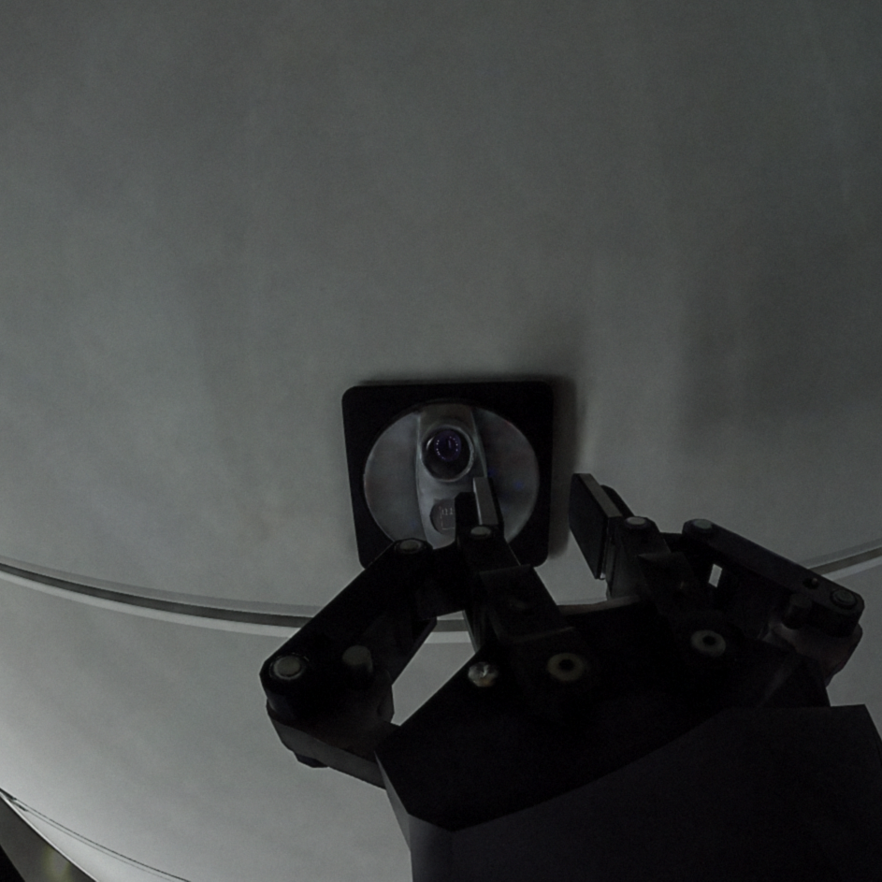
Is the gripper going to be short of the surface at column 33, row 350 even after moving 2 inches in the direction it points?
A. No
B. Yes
A
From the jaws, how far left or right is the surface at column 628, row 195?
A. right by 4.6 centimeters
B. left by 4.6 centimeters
A
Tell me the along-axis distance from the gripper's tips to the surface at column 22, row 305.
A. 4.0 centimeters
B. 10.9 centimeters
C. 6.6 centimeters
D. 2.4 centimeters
A
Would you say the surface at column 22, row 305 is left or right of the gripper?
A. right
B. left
B
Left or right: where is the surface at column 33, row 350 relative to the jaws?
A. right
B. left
B
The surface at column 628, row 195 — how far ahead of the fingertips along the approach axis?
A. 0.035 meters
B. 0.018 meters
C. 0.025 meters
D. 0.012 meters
A
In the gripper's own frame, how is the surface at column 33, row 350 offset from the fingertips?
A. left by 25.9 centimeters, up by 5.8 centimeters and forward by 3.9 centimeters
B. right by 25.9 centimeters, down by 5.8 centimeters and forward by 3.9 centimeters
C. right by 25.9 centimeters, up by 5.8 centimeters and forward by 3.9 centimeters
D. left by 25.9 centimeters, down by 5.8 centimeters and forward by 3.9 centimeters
A
